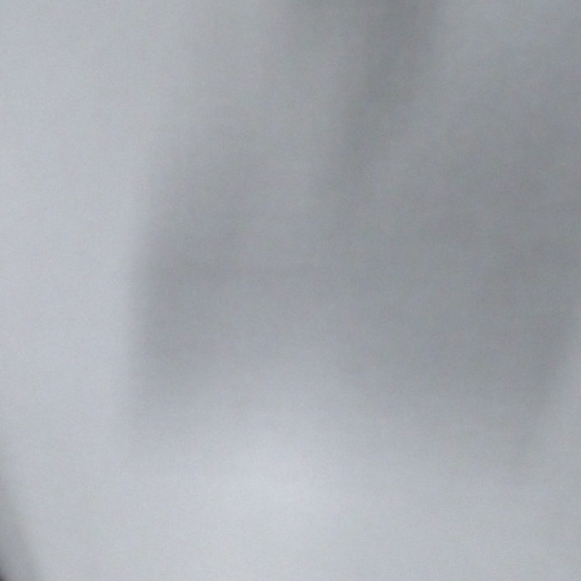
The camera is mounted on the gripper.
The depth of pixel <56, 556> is 22 centimeters.
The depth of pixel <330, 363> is 20 centimeters.
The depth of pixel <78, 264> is 21 centimeters.
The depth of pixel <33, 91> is 20 centimeters.
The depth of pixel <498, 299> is 20 centimeters.
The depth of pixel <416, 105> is 20 centimeters.
